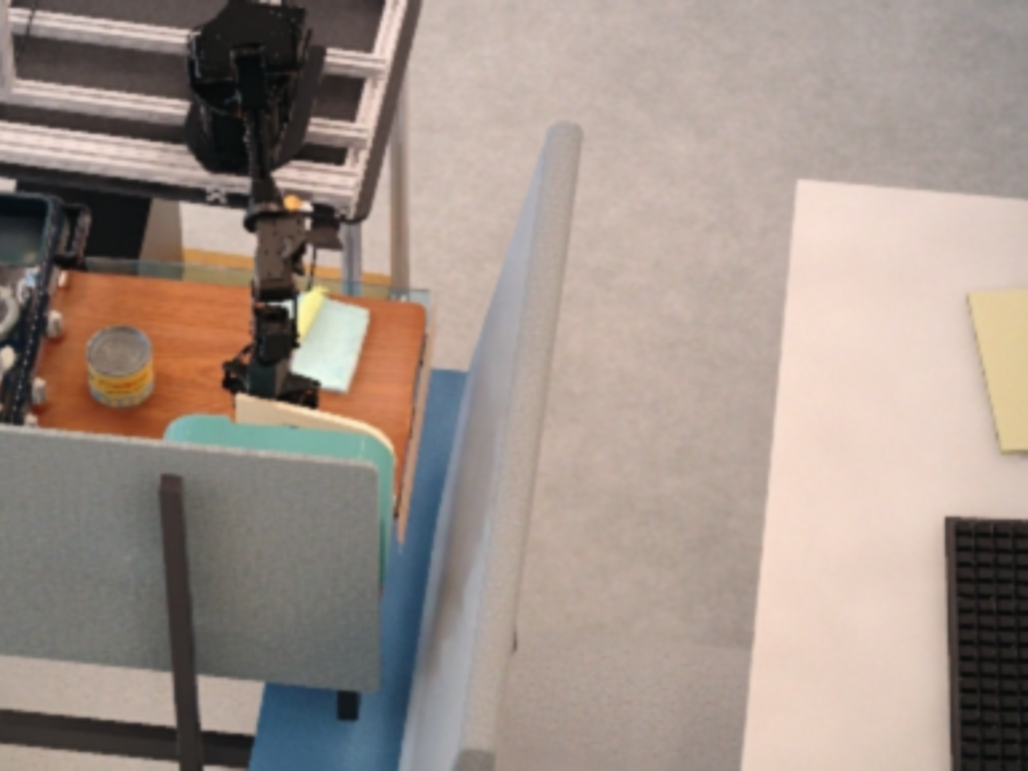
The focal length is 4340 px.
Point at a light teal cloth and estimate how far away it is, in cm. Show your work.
Pixel: (335, 325)
Opposite edges: (305, 335), (358, 355)
Span in the image = √((358 − 305)² + (355 − 335)²) = 57 px
Real span ≈ 6.1 cm
Distance from the camera = focal length × real span / span in the image = 4340 × 6.1 / 57 = 464.5 cm
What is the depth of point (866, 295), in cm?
451.1
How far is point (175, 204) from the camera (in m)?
5.137
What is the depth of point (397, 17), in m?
4.840
